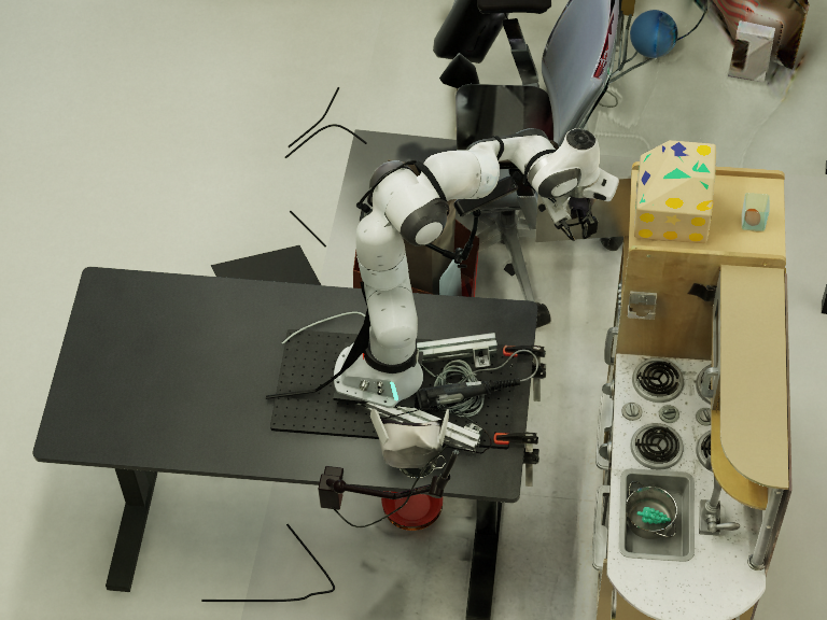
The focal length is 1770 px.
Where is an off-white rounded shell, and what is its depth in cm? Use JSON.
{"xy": [403, 439], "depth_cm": 422.3}
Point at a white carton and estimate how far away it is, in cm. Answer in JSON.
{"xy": [758, 53], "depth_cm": 592.4}
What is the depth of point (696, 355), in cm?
468.4
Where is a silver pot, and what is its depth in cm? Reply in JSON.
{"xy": [632, 506], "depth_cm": 451.7}
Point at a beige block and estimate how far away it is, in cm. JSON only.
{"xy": [661, 211], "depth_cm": 428.4}
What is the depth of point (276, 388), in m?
4.512
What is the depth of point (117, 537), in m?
5.031
